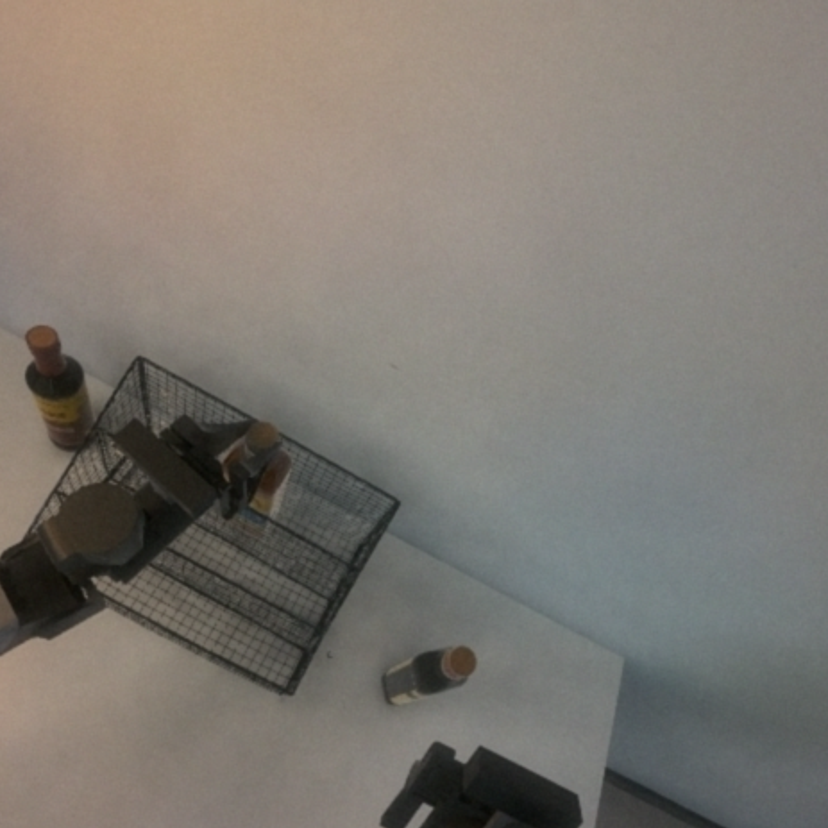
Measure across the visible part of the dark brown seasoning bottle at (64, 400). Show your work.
Real span ≈ 6.6 cm
Edges: (39, 411), (87, 391)
Apparent span = sqrt((87 - 39)^2 + (411 - 391)^2) = 52 px
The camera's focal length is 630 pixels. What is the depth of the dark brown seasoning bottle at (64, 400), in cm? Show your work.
Depth = focal length * real span / apparent span = 630 * 6.6 / 52 = 80.0 cm
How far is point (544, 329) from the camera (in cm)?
55.1
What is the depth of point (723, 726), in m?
1.116
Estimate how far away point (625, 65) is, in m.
0.369
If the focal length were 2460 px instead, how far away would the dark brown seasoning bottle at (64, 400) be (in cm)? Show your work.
Depth = focal length * real span / apparent span = 2460 * 6.6 / 52 = 312.2 cm
